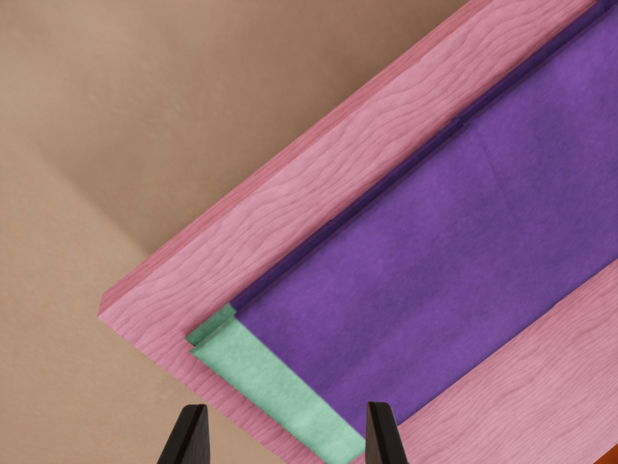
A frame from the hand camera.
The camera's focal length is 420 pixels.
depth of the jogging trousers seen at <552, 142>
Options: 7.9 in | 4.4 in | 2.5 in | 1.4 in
7.9 in
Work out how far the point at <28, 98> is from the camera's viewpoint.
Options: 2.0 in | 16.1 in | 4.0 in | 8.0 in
8.0 in
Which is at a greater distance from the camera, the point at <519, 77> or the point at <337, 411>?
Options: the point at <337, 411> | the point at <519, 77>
the point at <337, 411>
